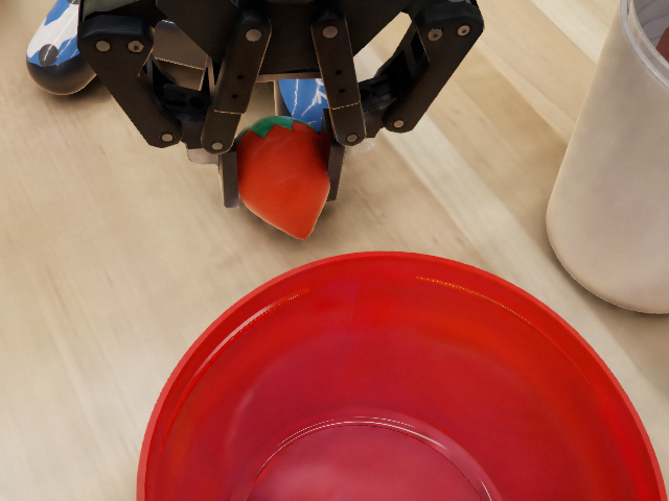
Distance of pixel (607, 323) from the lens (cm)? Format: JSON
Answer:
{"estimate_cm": 33.5}
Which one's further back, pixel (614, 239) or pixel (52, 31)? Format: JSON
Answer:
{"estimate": "pixel (52, 31)"}
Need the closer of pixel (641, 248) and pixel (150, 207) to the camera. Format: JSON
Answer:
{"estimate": "pixel (641, 248)"}
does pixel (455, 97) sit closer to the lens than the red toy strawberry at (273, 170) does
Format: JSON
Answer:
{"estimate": false}
